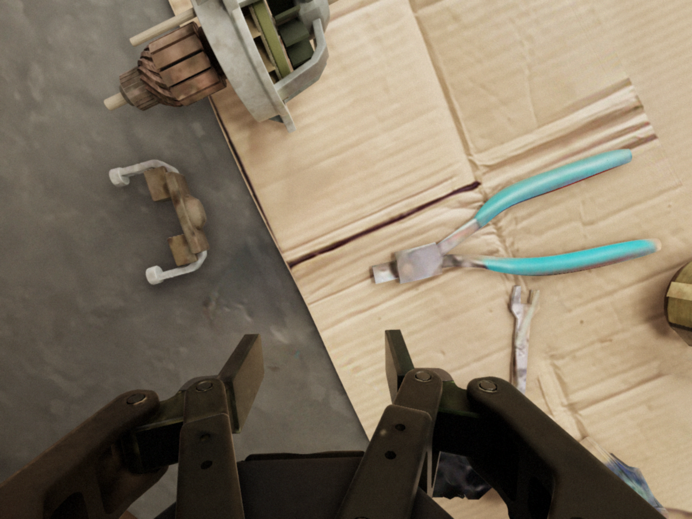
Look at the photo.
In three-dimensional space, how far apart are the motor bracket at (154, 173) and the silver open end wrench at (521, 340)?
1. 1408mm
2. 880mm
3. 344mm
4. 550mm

3. 344mm

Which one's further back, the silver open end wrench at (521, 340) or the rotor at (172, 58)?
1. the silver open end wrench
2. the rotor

1. the silver open end wrench

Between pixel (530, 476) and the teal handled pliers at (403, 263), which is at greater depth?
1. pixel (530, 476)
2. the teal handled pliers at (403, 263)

2. the teal handled pliers at (403, 263)

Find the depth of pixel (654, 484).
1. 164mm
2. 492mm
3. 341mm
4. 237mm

3. 341mm

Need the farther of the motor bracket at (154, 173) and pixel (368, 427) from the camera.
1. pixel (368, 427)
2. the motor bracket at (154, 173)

1. pixel (368, 427)

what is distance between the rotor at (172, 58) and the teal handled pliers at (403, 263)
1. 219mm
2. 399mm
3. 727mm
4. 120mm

1. 219mm

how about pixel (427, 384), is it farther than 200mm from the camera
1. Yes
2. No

2. No

